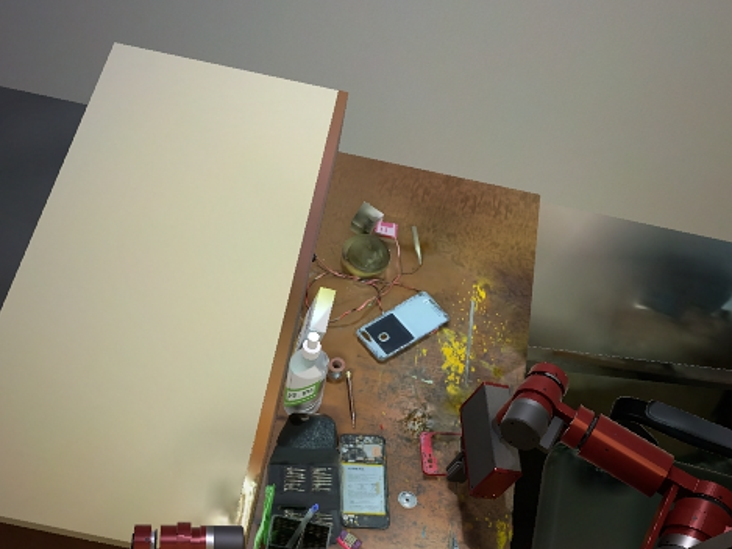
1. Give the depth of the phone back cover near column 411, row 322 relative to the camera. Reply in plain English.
2.05 metres, roughly.
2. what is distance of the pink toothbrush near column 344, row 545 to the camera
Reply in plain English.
Looks like 1.79 metres.
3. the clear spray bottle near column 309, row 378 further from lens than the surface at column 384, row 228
No
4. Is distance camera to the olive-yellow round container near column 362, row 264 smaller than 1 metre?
No
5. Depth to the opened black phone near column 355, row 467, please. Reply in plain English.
Its depth is about 1.87 metres.
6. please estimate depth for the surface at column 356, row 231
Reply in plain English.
Somewhere near 2.16 metres.
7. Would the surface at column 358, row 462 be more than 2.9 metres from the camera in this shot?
No
